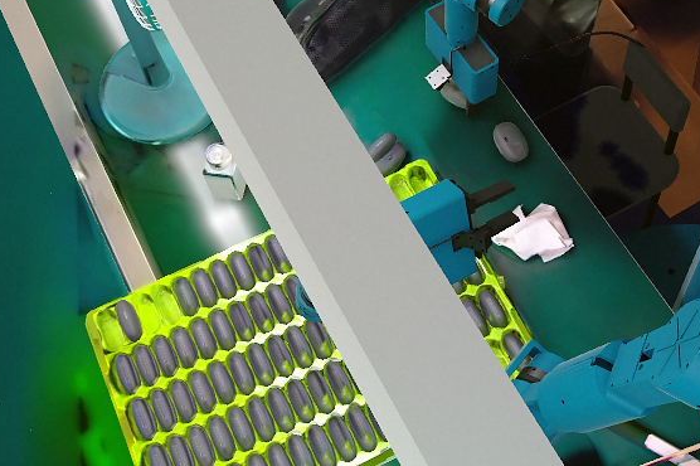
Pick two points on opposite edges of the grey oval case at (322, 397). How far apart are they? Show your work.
Physical size: about 6.7 cm
Edges: (309, 371), (330, 412)
Size in pixels = sqrt((330 - 309)^2 + (412 - 371)^2) = 46 px
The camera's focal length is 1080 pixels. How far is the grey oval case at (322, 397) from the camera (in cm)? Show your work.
Depth = focal length * physical size / size in pixels = 1080 * 6.7 / 46 = 157.3 cm
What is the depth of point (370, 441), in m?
1.50
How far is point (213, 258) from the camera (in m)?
1.68
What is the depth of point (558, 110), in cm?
211.3
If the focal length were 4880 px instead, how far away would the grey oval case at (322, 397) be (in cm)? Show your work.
Depth = focal length * physical size / size in pixels = 4880 * 6.7 / 46 = 710.8 cm
